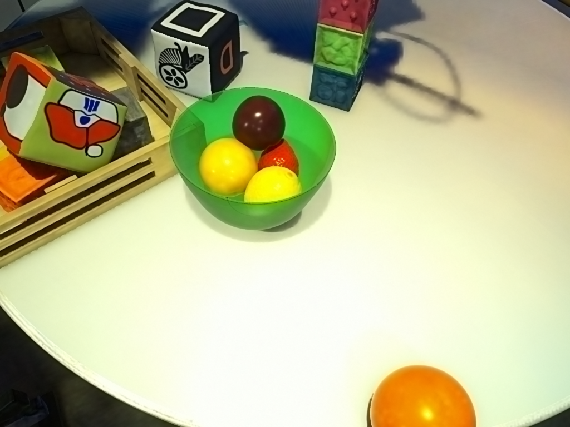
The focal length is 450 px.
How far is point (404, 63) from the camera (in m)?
0.646
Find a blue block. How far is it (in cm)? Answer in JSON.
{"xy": [341, 97], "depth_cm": 56.5}
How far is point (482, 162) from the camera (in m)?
0.536
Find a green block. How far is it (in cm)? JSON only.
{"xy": [337, 43], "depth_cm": 51.4}
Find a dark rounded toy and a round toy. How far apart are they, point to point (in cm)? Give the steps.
Dark rounded toy: pixel (259, 124), depth ~ 43.4 cm
Round toy: pixel (220, 164), depth ~ 43.5 cm
Offset in the image plane ~ 5.3 cm
Depth offset = 43.5 - 43.4 = 0.1 cm
Total distance = sqrt(offset in the image plane**2 + depth offset**2) = sqrt(5.3**2 + 0.1**2) = 5.3 cm
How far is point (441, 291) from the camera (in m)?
0.430
